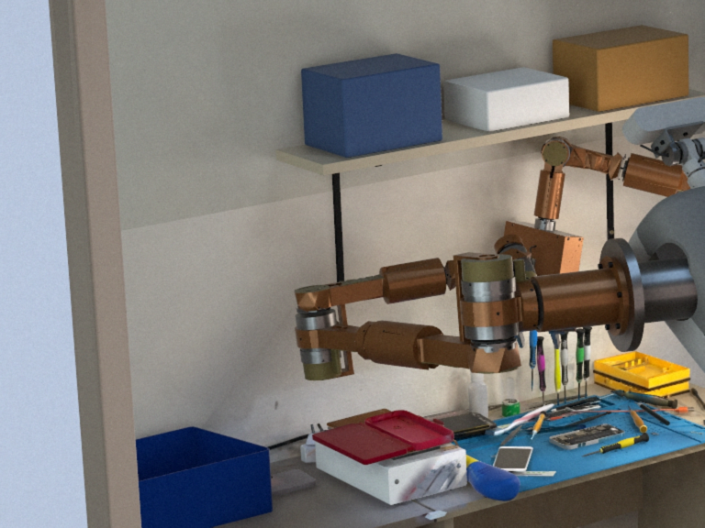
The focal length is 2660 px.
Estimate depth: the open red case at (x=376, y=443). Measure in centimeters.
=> Approximately 428 cm.
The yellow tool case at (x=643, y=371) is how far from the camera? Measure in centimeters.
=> Approximately 482 cm.
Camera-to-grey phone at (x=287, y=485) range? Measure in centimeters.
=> Approximately 437 cm.
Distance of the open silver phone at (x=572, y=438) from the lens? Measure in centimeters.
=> Approximately 453 cm.
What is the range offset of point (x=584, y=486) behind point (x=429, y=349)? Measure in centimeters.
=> Approximately 92 cm.
